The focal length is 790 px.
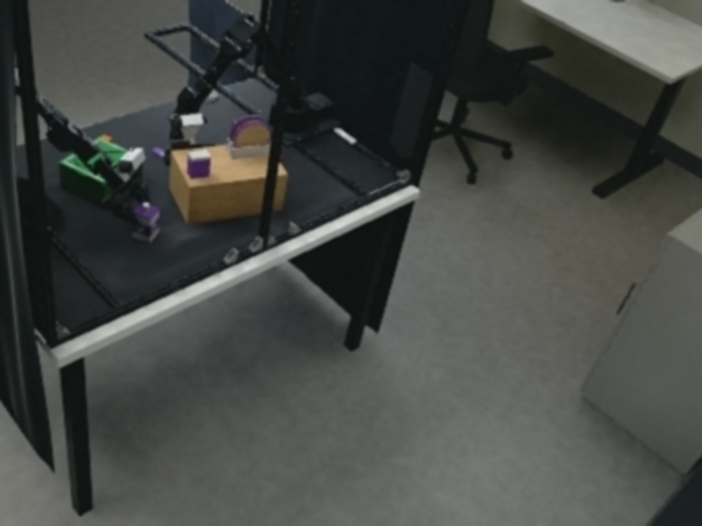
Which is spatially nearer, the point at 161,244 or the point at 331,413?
the point at 161,244

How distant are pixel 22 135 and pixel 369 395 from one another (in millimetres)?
2022

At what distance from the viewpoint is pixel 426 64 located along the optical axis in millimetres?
2315

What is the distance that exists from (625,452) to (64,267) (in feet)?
6.525

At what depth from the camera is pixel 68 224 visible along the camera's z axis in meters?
2.052

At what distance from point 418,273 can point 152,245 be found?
4.937 feet

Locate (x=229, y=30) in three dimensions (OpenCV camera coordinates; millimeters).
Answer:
(-348, -665, 2249)

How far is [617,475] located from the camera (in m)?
2.704

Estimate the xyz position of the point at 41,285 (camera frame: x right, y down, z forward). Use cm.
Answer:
(-64.1, 4.6, 162.4)

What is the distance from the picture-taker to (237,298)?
3.013 metres

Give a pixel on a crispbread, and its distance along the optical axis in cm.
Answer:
(244, 135), 215.5 cm

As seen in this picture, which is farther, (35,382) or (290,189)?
(290,189)

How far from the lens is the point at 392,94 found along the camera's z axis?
2.448 m

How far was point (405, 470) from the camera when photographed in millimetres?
2560

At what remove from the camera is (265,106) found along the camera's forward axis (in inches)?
105.44

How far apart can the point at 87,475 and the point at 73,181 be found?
0.802 m

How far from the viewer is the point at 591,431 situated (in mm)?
2833

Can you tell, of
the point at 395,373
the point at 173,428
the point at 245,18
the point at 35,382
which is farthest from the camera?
the point at 395,373
